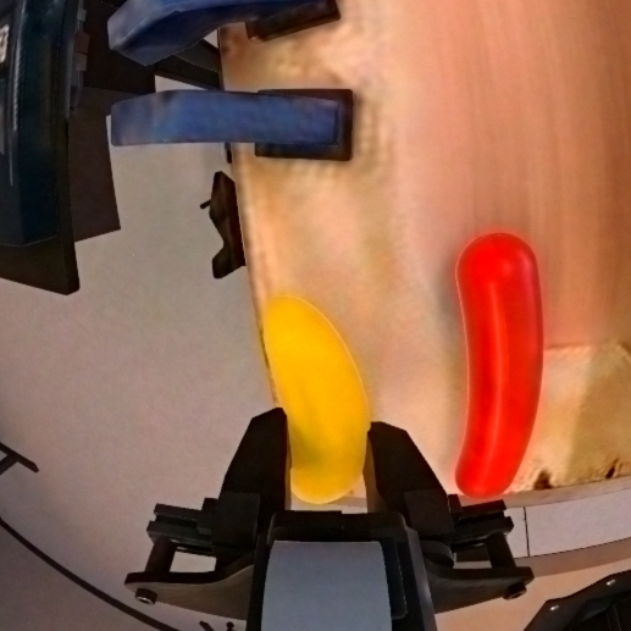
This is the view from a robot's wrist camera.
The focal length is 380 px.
The yellow banana near (314, 365) measures 1.0 inches across.
Measured from the camera, the yellow banana near (314, 365) is 4.2 inches away.
